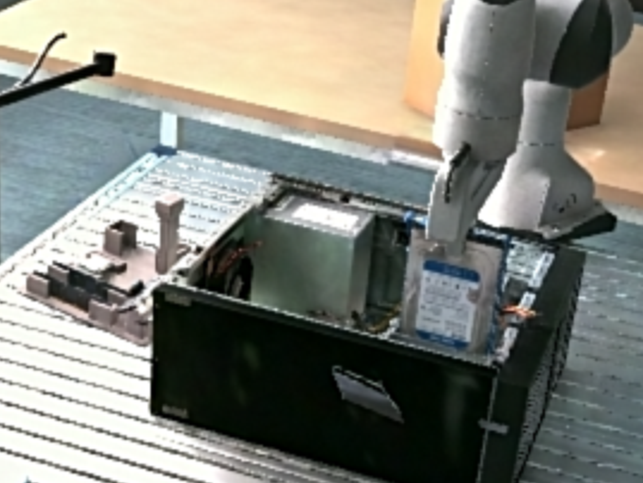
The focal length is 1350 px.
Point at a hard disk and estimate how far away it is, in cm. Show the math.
Pixel: (445, 297)
Opposite edges: (406, 274), (501, 295)
Apparent size = sqrt((501 - 406)^2 + (295 - 274)^2) = 97 px
Actual size: about 10.7 cm
Depth = focal length * actual size / apparent size = 1350 * 10.7 / 97 = 148.9 cm
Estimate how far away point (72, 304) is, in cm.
176.9
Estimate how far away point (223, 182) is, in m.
2.180
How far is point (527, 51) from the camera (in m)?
1.329
